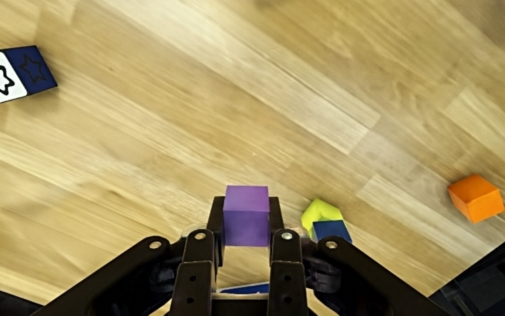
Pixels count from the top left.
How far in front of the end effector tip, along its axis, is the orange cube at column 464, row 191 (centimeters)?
Approx. 6.1 centimeters.
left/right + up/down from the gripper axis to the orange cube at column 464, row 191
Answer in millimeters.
You'd move 181 millimeters right and 18 millimeters down.
